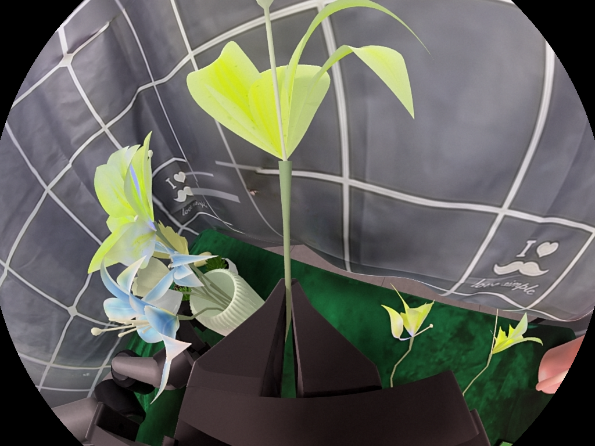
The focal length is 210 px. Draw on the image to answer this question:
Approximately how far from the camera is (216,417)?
0.030 meters

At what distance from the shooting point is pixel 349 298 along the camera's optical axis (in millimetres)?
350

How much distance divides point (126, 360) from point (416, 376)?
1.338 ft

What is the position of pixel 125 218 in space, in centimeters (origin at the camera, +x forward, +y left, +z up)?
(22.7, 23.8, 0.6)

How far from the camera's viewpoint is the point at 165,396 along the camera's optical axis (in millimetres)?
276

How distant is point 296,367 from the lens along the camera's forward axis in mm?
83

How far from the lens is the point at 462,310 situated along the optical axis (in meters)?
0.268

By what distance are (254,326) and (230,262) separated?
0.374 metres

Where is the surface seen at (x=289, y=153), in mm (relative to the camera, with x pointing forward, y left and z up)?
(83, 3, 28)

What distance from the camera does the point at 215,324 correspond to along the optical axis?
0.197 m

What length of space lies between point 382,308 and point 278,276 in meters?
0.209

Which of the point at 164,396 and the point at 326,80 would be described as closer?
the point at 326,80

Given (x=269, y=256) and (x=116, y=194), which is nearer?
(x=116, y=194)

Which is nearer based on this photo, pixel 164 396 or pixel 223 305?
pixel 223 305

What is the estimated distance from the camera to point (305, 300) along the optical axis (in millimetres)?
85

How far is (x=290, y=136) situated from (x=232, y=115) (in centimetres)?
2.5

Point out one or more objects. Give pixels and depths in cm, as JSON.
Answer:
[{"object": "blue lily", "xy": [148, 327], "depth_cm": 14.1}, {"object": "yellow lily", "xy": [298, 93], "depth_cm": 6.8}]

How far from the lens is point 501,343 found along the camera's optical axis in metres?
0.188
